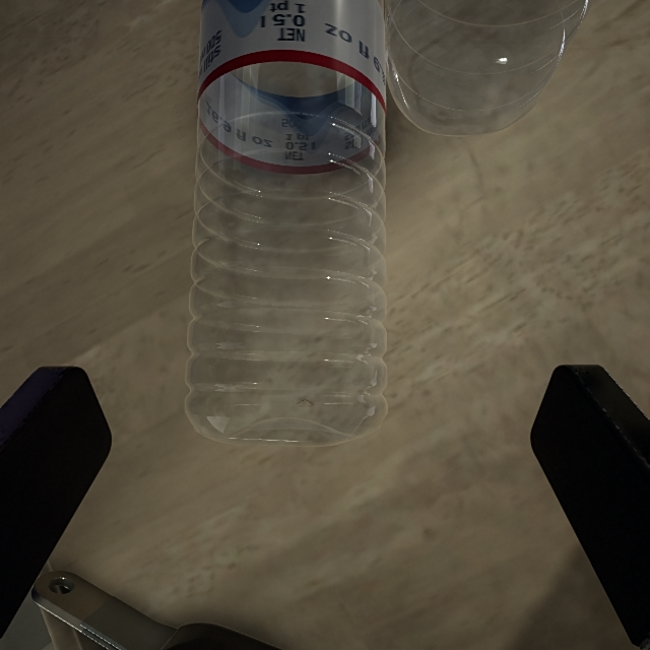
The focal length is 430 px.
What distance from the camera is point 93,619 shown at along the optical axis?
0.495ft

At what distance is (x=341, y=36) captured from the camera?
0.121 meters

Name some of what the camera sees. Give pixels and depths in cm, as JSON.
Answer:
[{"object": "clear plastic bottle", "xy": [302, 374], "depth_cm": 10.6}]

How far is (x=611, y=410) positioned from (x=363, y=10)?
0.128 m

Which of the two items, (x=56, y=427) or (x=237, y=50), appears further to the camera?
(x=237, y=50)

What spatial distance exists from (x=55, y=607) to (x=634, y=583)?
17.7 cm

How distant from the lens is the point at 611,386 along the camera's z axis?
70 millimetres

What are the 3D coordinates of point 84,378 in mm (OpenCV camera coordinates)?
(-44, 10, 78)

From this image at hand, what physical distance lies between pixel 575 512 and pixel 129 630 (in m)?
0.158

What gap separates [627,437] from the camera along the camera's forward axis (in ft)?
0.199

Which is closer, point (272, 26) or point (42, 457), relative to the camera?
point (42, 457)

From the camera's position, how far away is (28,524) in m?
0.063

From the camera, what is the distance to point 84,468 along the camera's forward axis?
0.077 meters

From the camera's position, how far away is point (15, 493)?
0.198ft

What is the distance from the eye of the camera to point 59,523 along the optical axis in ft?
0.230

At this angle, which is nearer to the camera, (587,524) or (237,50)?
(587,524)

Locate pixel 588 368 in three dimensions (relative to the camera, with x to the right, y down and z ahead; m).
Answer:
(0.046, 0.007, 0.074)
